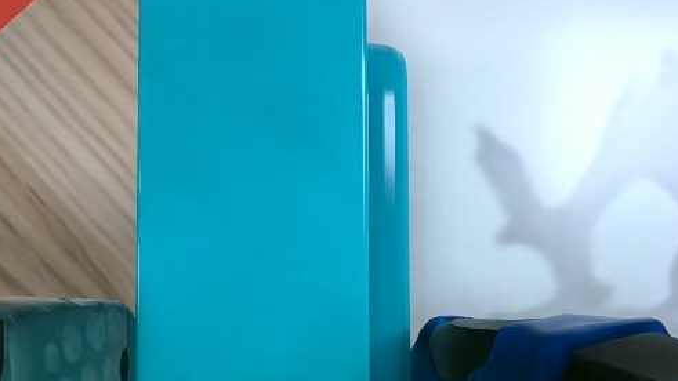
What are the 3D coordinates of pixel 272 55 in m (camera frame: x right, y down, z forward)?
(-0.006, -0.011, 0.092)

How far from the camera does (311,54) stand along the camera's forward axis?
9.3 cm

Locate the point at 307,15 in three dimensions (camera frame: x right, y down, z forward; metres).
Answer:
(-0.003, -0.015, 0.093)

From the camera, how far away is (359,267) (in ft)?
0.300

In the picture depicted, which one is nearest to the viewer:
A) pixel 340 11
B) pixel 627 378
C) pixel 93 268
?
pixel 627 378

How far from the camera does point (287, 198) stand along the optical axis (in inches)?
3.60

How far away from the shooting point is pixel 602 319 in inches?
3.25

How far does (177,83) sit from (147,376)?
0.079 feet

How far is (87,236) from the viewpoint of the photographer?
0.250 meters

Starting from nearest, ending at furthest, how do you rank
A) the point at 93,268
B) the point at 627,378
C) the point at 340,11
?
the point at 627,378 → the point at 340,11 → the point at 93,268

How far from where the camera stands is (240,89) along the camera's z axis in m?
0.092

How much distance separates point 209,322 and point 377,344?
1.5 cm

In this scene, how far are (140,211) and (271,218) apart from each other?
0.011 meters

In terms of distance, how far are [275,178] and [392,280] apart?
14 millimetres

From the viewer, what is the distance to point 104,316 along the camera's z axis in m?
0.086

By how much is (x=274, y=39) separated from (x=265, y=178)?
12 millimetres

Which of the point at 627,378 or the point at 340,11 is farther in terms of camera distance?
the point at 340,11

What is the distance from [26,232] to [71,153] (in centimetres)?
2.1

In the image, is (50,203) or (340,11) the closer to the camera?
(340,11)

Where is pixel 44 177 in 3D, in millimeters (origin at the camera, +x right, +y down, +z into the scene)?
(-67, -3, 250)

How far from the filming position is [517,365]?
80mm

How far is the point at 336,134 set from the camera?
9.2 cm

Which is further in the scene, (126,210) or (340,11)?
(126,210)
